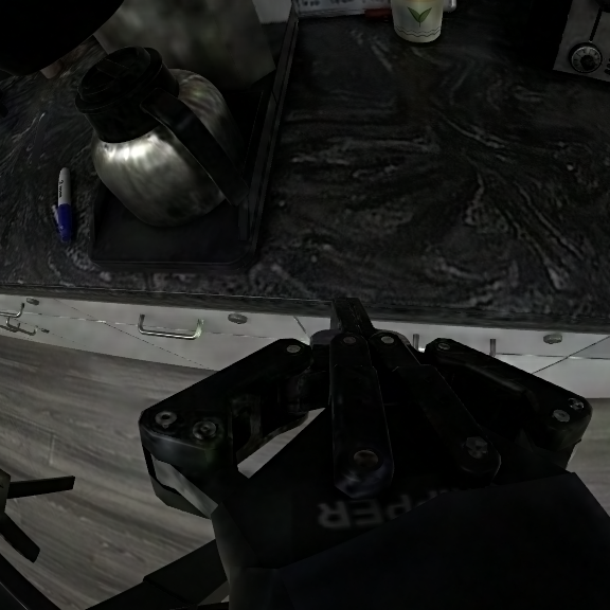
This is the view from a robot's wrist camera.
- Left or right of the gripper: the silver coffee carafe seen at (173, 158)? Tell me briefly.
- My answer: left.
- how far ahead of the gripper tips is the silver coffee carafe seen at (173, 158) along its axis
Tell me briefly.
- 22.1 centimetres or so.
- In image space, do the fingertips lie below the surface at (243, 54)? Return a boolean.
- True.
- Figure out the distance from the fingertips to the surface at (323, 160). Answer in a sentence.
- It measures 31.8 centimetres.
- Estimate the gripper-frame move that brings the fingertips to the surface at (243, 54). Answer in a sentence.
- The surface at (243, 54) is 7.0 centimetres left, 18.2 centimetres up and 33.1 centimetres forward.
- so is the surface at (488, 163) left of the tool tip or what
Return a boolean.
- false
